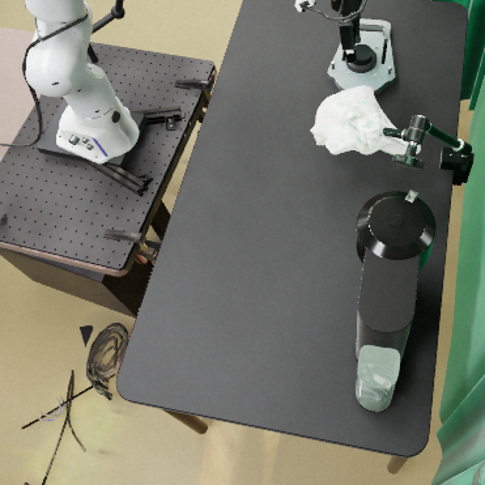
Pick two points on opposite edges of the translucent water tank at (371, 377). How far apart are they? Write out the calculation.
Physical size ≈ 6.9 cm
Opposite edges: (357, 375), (395, 381)
Apparent size = √((395 - 357)² + (381 - 375)²) = 38 px
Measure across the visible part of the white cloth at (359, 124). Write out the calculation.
Physical size ≈ 16.1 cm
Opposite edges: (359, 151), (360, 86)
Apparent size = √((360 - 359)² + (151 - 86)²) = 65 px
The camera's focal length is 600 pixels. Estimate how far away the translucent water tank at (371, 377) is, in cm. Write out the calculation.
Distance from the camera = focal length × physical size / apparent size = 600 × 6.9 / 38 = 108.9 cm
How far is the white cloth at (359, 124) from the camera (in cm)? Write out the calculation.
Distance from the camera = focal length × physical size / apparent size = 600 × 16.1 / 65 = 148.6 cm
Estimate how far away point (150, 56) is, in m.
1.794
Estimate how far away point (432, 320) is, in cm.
134.2
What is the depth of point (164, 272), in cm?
145.4
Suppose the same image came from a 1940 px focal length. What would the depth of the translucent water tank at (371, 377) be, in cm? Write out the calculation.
Distance from the camera = focal length × physical size / apparent size = 1940 × 6.9 / 38 = 352.3 cm
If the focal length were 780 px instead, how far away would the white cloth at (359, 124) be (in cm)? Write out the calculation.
Distance from the camera = focal length × physical size / apparent size = 780 × 16.1 / 65 = 193.2 cm
